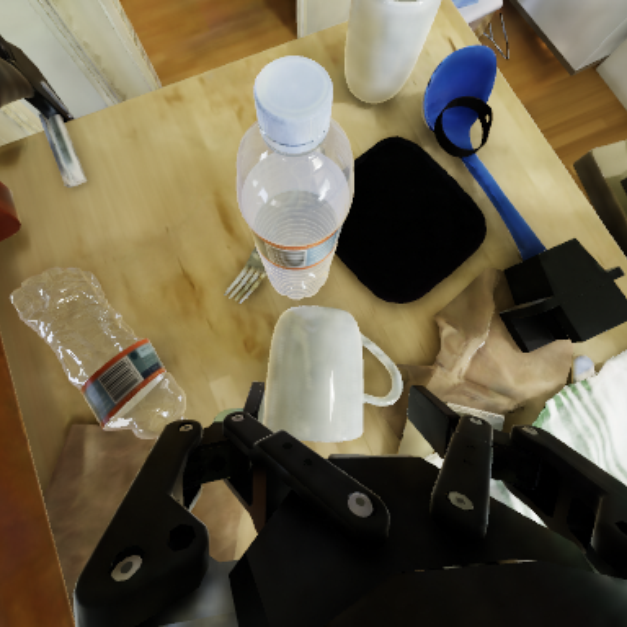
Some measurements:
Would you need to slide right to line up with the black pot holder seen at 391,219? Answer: Yes.
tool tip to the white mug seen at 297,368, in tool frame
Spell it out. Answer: One inch left, zero inches up, one inch forward.
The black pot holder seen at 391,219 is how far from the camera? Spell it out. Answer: Eleven inches.
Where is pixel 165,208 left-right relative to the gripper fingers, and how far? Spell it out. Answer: Seven inches left.
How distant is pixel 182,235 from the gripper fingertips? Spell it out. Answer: Nine inches.
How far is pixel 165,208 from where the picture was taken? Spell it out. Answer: Twelve inches.
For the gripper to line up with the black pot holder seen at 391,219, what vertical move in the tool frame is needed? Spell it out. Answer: Five inches up.
